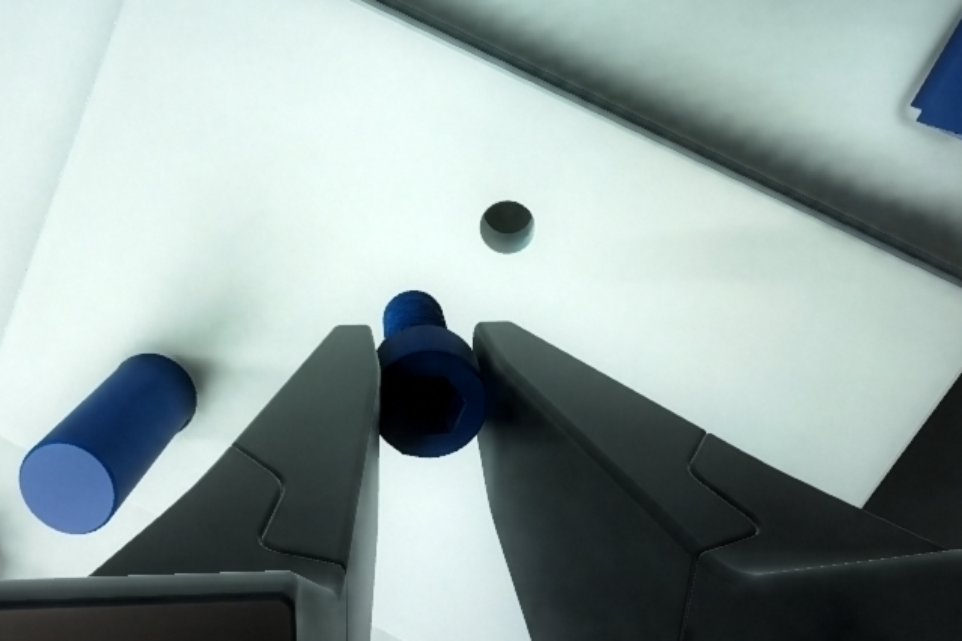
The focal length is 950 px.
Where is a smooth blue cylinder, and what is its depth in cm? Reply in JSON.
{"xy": [101, 431], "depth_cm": 14.7}
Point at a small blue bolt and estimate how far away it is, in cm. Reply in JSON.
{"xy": [429, 402], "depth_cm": 10.5}
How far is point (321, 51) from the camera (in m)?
0.156
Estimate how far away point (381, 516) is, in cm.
17.6
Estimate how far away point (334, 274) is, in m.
0.166
